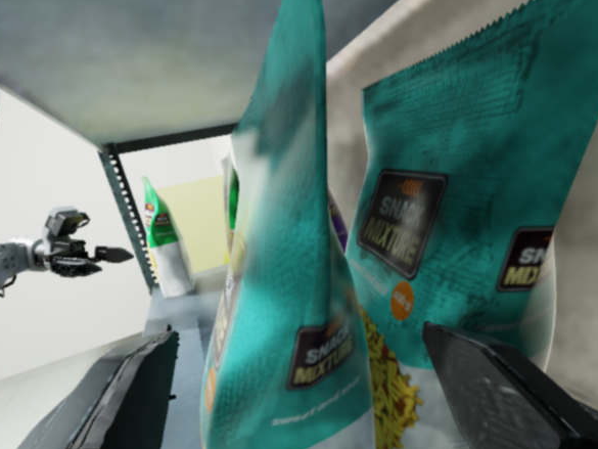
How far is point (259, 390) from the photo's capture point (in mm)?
100

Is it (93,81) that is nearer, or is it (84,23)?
(84,23)

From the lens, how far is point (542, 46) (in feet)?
0.421

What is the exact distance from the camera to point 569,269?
272 millimetres

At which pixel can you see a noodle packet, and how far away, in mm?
[164,236], 676 mm

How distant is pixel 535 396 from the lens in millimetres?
60

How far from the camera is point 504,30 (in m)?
0.145

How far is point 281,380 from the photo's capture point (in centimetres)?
9.8

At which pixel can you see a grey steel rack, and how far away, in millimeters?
[128,222], 796 millimeters

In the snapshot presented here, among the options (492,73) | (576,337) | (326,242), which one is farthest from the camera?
(576,337)

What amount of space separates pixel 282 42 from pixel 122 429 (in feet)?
0.320

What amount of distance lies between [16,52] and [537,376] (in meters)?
0.441

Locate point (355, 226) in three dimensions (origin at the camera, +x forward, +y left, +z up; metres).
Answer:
(0.244, -0.041, -0.007)

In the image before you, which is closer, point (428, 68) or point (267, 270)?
point (267, 270)

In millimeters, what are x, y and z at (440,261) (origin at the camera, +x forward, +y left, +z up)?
(152, -66, -21)

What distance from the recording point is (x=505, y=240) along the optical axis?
133mm

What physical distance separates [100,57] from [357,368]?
1.345 feet

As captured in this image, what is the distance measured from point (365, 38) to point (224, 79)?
0.218m

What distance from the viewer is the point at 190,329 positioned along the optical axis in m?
0.504
